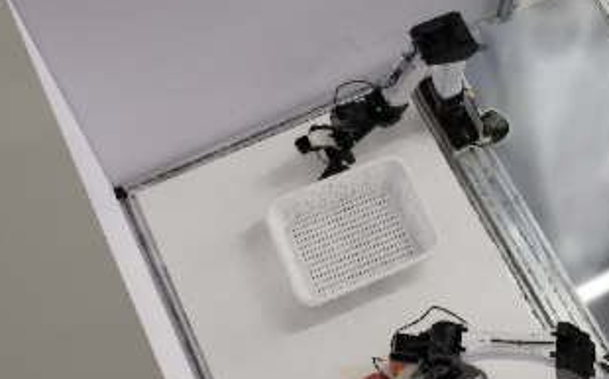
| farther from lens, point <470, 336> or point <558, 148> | point <558, 148> |
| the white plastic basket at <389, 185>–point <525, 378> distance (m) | 0.55 |
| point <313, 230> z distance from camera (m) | 2.50 |
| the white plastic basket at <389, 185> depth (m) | 2.53 |
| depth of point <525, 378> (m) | 2.36 |
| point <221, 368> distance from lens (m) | 2.40 |
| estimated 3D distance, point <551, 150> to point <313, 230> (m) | 0.62 |
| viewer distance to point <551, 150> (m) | 2.57 |
